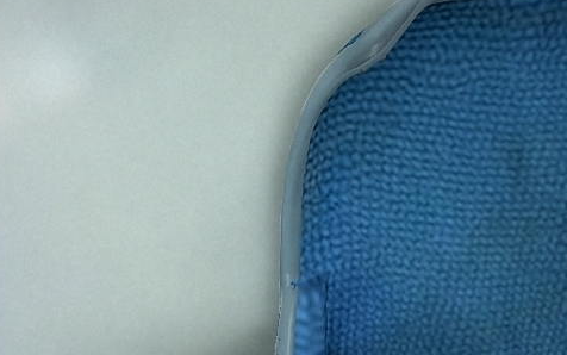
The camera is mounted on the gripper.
From the viewpoint of this photo, point 374,166 is 11.2 centimetres away.
From the lens, point 64,350 is about 13.0 centimetres away.
Looking through the camera, point 375,265 is about 11.8 centimetres away.
